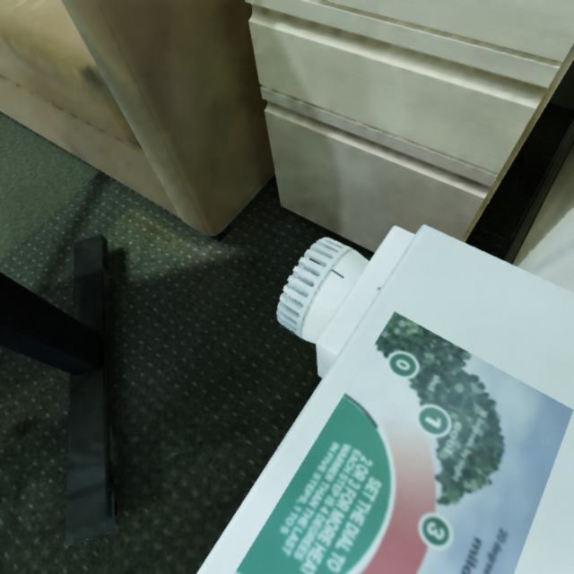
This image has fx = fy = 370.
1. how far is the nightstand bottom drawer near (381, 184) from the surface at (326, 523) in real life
556 mm
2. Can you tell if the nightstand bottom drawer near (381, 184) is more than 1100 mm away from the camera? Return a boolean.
False
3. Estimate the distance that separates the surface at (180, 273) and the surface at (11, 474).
516 mm
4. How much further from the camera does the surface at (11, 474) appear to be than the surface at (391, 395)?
571 mm
